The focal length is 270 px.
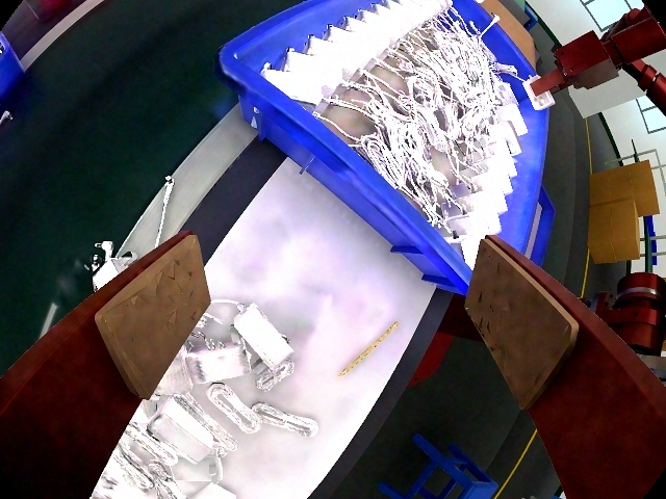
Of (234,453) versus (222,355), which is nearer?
(222,355)

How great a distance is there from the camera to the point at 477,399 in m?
1.315

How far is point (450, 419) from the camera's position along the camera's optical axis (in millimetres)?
1233

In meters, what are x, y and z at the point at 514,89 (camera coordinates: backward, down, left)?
(-0.420, -0.337, -0.383)

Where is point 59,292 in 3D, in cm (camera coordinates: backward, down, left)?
(-17.2, 4.3, 27.0)

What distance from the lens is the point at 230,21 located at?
251 millimetres

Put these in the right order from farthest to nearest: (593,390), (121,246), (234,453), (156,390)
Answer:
1. (234,453)
2. (121,246)
3. (156,390)
4. (593,390)

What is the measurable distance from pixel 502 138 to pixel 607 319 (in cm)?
33.0

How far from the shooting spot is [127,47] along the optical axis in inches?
7.98

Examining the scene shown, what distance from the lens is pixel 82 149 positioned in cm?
18.7

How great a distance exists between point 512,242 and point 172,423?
0.382 meters

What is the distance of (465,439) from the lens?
1.277m

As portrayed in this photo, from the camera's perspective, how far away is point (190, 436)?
0.162m

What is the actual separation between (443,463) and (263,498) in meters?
1.143

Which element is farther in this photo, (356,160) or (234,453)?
(234,453)

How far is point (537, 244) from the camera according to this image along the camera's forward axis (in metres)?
1.132

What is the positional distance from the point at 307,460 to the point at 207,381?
0.161m
